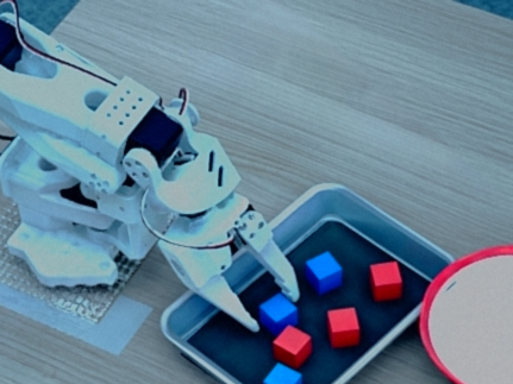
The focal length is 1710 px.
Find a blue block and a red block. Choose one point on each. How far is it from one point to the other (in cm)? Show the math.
Blue block: pixel (280, 383), depth ≈ 119.5 cm
Red block: pixel (344, 323), depth ≈ 122.2 cm
Offset in the image plane ≈ 6.3 cm
Depth offset = 122.2 − 119.5 = 2.7 cm
Straight-line distance = √(offset in the image plane² + depth offset²) = √(6.3² + 2.7²) = 6.9 cm
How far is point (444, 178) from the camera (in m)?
1.33
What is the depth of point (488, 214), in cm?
130.3
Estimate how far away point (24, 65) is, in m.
1.21
